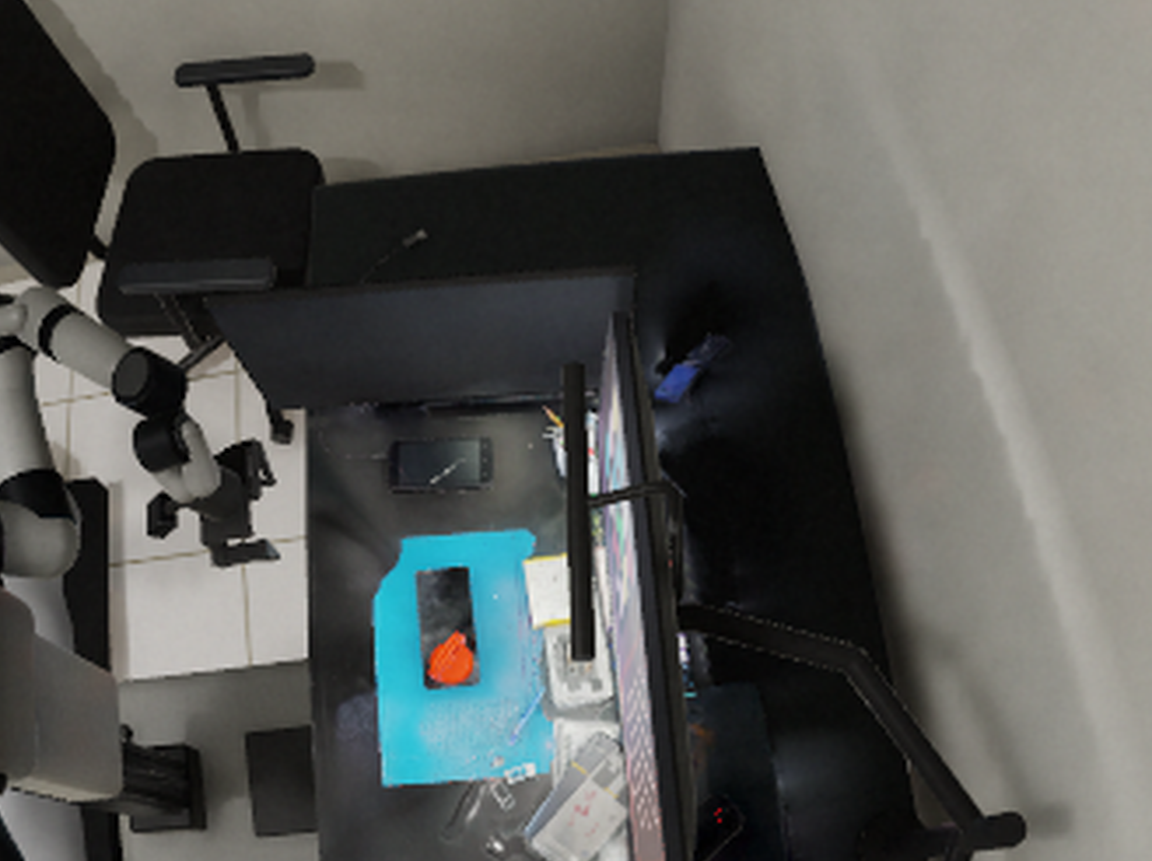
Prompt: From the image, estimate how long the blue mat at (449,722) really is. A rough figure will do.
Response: 0.3 m

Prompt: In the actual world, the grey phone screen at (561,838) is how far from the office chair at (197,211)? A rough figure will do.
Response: 1.5 m

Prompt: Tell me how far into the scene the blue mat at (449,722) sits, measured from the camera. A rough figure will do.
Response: 1.3 m

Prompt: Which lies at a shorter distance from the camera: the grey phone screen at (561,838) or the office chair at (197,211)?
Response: The grey phone screen

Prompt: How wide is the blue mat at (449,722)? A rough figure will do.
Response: 0.2 m

